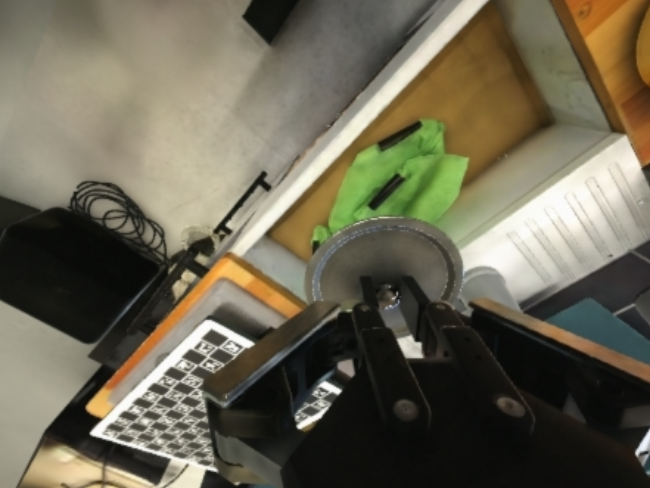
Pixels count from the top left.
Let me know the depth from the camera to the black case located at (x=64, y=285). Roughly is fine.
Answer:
34 inches
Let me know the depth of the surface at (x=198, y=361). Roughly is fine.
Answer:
12 inches
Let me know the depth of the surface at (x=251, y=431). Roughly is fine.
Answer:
3 inches
